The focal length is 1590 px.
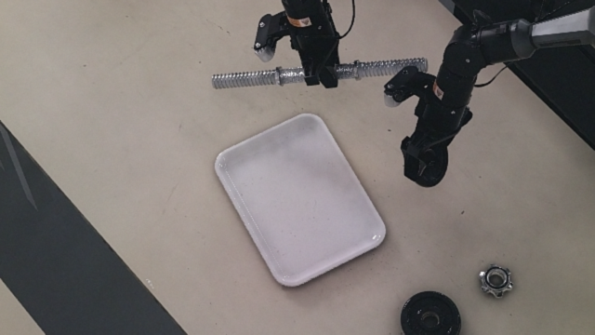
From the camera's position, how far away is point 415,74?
2426 mm

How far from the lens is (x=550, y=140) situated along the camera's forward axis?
2.626 meters

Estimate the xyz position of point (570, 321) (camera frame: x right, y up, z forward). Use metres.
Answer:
(0.427, -0.241, 2.497)

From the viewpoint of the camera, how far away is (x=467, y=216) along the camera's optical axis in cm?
257.1

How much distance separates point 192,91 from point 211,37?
107 mm

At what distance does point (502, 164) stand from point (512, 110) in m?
0.101

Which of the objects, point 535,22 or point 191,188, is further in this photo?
point 191,188

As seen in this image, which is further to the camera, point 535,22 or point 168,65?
point 168,65

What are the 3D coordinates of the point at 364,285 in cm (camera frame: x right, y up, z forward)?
(10.7, -18.6, 252.3)

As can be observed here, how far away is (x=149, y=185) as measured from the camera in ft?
8.516

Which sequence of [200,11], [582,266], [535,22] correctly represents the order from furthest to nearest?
1. [200,11]
2. [582,266]
3. [535,22]

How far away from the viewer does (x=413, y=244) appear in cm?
255.2

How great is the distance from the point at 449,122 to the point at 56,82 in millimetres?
696

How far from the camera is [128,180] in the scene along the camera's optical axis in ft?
8.528

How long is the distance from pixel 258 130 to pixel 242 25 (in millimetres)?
201

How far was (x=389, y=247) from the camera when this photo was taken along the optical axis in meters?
2.550

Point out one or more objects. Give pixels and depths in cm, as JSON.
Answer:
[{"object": "white tray", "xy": [337, 220], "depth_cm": 256.5}, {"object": "black plate", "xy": [447, 318], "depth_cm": 247.0}, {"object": "silver star nut", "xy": [498, 294], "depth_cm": 250.6}, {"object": "silver dumbbell bar", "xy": [247, 78], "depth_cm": 258.9}]

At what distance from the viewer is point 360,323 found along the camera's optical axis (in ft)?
8.193
